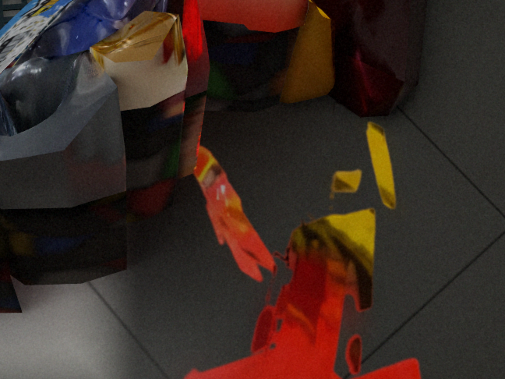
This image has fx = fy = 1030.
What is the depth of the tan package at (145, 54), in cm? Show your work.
Physical size: about 7.3 cm
Edge pixels: (129, 22), (167, 98)
Apparent size = sqrt((167 - 129)^2 + (98 - 22)^2) = 85 px
Distance = focal length * physical size / apparent size = 1030 * 7.3 / 85 = 88.5 cm
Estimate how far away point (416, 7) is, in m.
1.19
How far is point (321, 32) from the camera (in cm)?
106.0
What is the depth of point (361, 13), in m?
1.14
